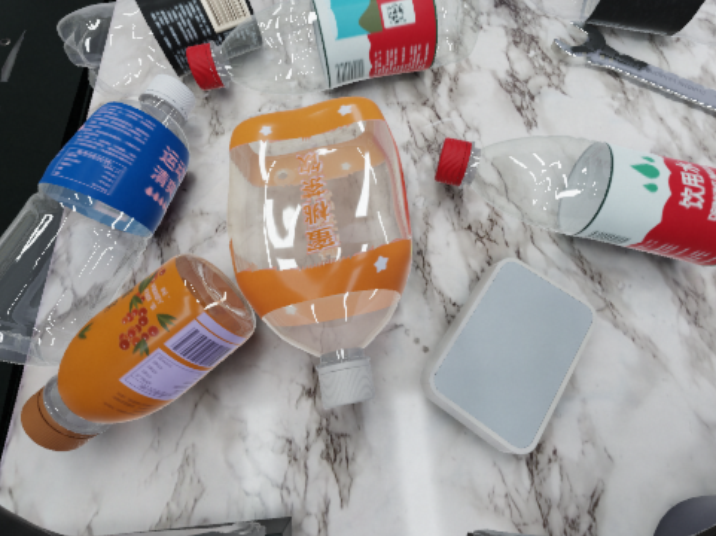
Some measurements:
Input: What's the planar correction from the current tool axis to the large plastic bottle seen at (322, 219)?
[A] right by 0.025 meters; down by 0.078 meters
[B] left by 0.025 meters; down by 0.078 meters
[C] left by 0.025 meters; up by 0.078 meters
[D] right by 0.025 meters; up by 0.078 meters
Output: C
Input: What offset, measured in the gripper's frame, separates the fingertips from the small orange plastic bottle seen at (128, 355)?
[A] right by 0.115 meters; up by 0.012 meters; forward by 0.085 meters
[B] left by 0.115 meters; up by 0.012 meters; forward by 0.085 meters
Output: B
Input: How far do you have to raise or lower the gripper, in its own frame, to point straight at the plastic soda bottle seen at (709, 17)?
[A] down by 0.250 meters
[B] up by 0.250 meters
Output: B
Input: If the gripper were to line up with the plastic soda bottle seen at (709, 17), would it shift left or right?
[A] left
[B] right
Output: B
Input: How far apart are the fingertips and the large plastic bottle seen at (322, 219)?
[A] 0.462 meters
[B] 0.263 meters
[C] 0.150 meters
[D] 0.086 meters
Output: C
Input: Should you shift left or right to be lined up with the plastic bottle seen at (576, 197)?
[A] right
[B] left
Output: A
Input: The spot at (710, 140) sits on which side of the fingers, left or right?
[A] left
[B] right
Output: B
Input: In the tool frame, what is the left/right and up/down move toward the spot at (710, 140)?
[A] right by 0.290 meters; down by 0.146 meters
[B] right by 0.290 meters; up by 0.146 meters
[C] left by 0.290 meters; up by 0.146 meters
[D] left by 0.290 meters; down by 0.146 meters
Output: B
